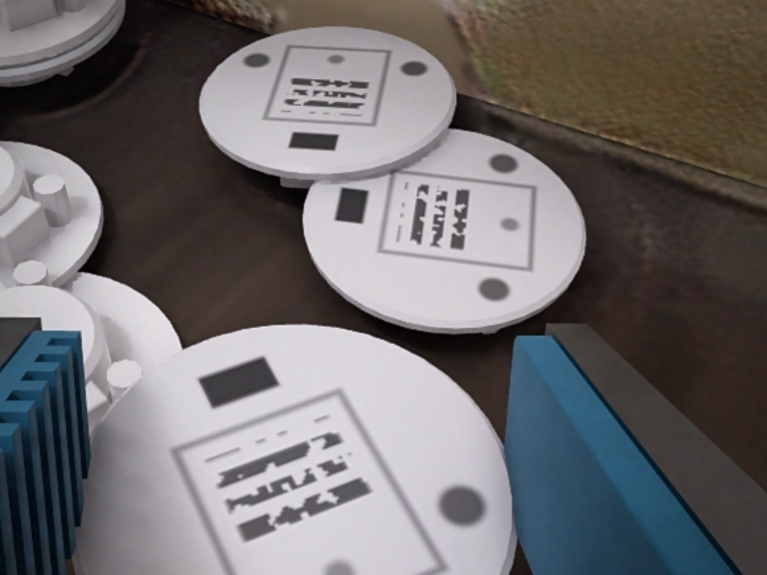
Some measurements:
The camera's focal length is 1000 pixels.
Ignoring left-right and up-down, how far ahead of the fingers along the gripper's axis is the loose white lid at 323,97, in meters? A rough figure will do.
0.07
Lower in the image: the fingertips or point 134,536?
point 134,536
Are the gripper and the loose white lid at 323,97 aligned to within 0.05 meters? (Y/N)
Y
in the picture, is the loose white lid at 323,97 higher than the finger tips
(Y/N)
Y
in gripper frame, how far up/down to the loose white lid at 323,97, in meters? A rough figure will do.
up by 0.02
